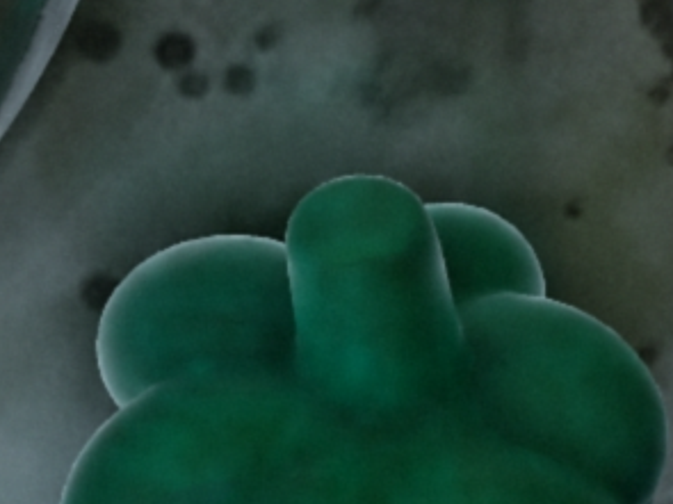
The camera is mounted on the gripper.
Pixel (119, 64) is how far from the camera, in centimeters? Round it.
Approx. 13cm
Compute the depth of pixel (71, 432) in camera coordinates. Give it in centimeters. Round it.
Approx. 14cm
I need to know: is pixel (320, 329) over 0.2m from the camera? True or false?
False
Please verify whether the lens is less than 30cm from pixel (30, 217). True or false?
True
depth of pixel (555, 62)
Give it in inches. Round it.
Approx. 5in
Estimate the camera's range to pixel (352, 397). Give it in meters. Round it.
Approx. 0.11m
